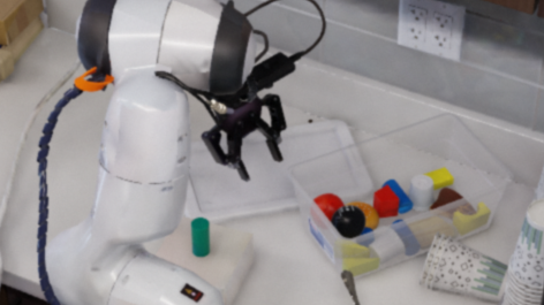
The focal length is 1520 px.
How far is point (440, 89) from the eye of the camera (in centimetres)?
263.9

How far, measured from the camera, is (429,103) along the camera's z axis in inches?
104.43

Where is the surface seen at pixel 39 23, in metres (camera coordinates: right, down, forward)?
(-0.453, -0.252, 2.982)

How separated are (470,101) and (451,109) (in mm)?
38

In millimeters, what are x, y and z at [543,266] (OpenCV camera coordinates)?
(396, 166, 2211)

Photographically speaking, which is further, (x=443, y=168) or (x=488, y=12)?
(x=443, y=168)

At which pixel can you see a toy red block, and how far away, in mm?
[390,198], 2565 mm

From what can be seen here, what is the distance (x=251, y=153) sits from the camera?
2704mm

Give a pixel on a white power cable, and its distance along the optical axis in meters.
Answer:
[10,188], 2.610 meters

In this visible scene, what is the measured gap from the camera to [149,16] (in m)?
1.81

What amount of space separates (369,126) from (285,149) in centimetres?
16.1

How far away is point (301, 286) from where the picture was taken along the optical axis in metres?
2.47

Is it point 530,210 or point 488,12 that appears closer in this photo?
point 530,210

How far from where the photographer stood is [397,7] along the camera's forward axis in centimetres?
257.6

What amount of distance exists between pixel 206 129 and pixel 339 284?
451 mm

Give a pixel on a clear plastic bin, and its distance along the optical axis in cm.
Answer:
(398, 152), 260.5 cm

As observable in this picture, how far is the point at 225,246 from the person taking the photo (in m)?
2.45

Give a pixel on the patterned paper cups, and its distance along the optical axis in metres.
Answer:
(480, 281), 2.409 metres

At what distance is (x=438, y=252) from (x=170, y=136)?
76.0 cm

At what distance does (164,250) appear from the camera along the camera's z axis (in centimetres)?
244.3

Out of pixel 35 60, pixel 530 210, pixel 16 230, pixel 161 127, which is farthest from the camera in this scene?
pixel 35 60
